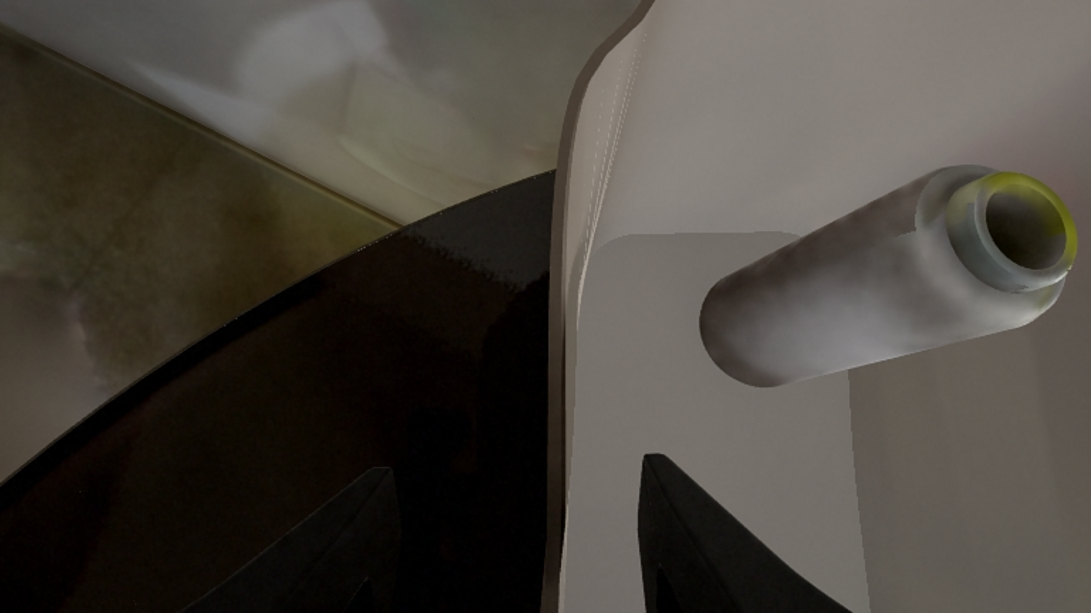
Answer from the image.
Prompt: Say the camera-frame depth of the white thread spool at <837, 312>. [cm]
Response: approximately 15.3 centimetres

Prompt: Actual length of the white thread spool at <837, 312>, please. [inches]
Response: approximately 4.3 inches

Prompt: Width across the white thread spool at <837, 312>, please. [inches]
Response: approximately 1.6 inches

